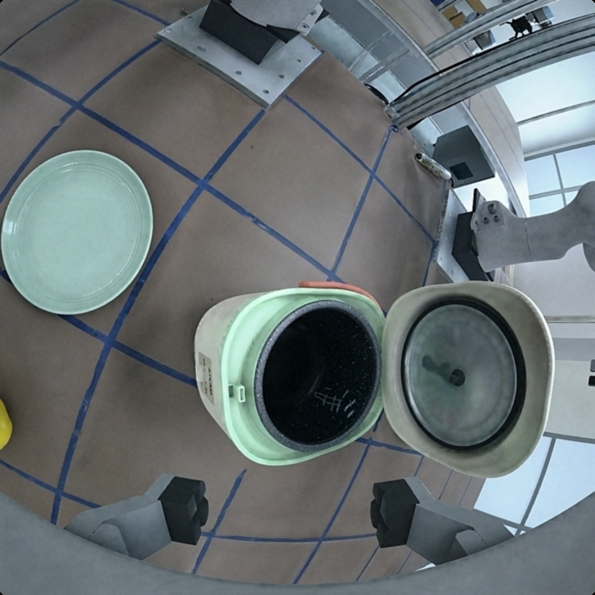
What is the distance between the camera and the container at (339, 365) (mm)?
341 mm from the camera.

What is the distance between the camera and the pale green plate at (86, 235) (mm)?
275 mm from the camera.

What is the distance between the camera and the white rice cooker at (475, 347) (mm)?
207 mm from the camera.

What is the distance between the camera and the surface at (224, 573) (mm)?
335 mm from the camera.

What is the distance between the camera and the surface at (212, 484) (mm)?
348 mm from the camera.

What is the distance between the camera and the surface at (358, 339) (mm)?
304 mm from the camera.

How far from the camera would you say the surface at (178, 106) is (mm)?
Roughly 338 mm from the viewpoint.

